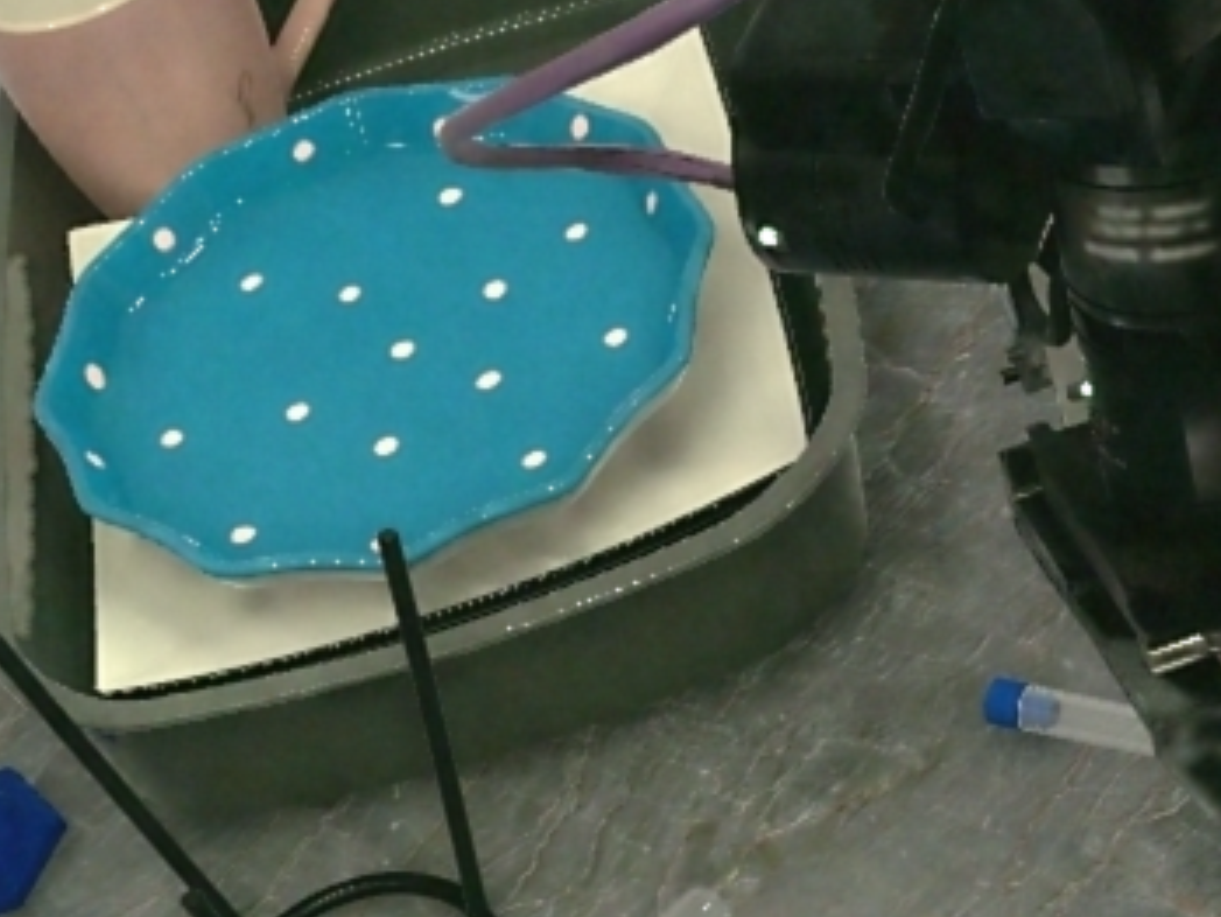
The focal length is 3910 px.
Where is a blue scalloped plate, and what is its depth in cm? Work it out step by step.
Position in the image: (407, 330)
Edge pixels: (70, 472), (694, 192)
Apparent size = sqrt((694 - 70)**2 + (472 - 192)**2) = 684 px
Real size ~ 19.4 cm
Depth = focal length * real size / apparent size = 3910 * 19.4 / 684 = 110.9 cm
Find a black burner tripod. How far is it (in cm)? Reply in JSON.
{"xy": [446, 771], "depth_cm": 99.9}
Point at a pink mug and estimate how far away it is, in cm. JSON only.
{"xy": [124, 92], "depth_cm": 119.1}
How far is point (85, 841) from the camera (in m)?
1.11
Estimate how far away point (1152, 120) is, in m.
0.78
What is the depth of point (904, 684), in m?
1.05
